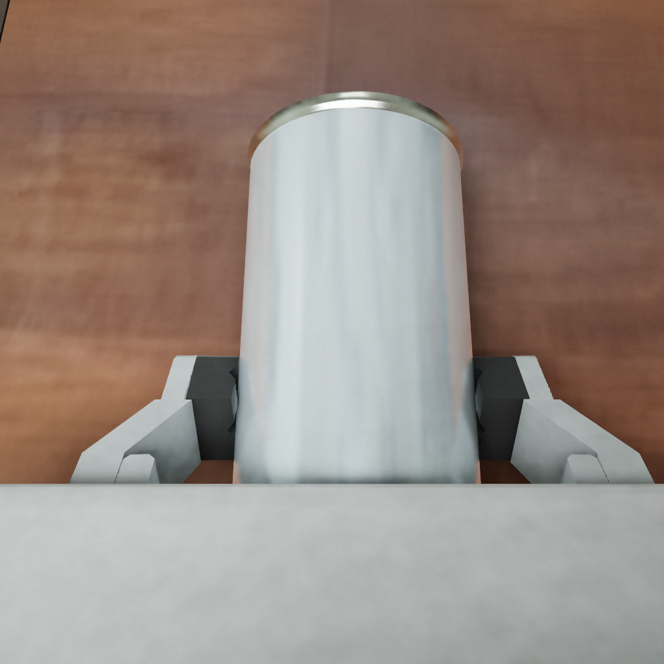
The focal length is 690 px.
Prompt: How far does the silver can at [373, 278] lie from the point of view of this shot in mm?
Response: 133 millimetres

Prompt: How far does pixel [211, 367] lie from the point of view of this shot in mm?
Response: 149 millimetres

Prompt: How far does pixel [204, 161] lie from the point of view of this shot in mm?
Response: 214 millimetres

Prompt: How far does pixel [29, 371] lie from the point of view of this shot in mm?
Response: 194 millimetres

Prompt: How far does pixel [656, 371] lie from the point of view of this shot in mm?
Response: 189 millimetres

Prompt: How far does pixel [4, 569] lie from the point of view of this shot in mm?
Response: 96 millimetres

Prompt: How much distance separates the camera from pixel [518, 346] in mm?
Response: 192 millimetres

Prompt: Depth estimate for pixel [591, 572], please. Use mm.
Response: 96 millimetres

